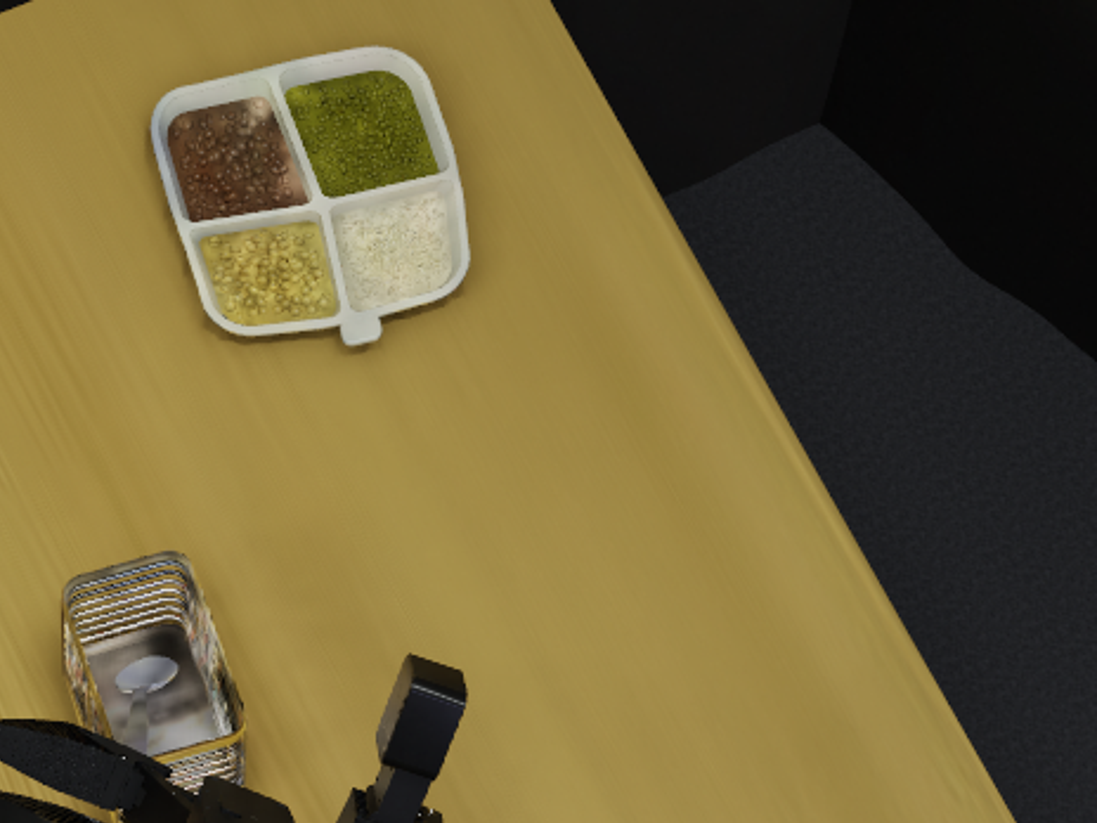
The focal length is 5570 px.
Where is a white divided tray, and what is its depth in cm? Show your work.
Location: (325, 183)
Opposite edges: (179, 237), (458, 171)
Size in the image = √((458 − 179)² + (237 − 171)²) = 287 px
Real size ≈ 16.3 cm
Distance = focal length × real size / size in the image = 5570 × 16.3 / 287 = 316.3 cm
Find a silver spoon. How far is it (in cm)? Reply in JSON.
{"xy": [161, 668], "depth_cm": 299.6}
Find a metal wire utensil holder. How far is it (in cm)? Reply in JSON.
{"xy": [213, 743], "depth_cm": 288.2}
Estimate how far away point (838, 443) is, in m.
3.926
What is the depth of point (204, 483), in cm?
306.6
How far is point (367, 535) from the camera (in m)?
3.052
